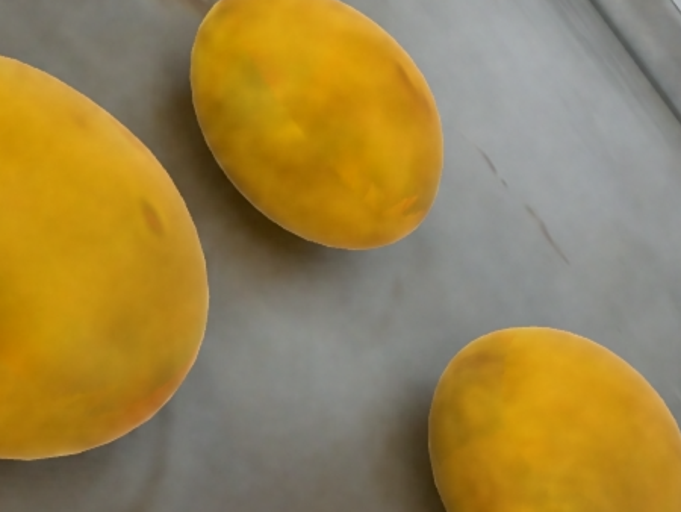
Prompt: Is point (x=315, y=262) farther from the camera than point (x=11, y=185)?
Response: yes

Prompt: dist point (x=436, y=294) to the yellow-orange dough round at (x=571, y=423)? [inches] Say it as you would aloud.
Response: three inches

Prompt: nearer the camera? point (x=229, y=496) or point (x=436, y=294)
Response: point (x=229, y=496)

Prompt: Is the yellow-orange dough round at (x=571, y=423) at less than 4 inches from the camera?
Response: no

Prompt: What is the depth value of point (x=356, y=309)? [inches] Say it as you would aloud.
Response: ten inches

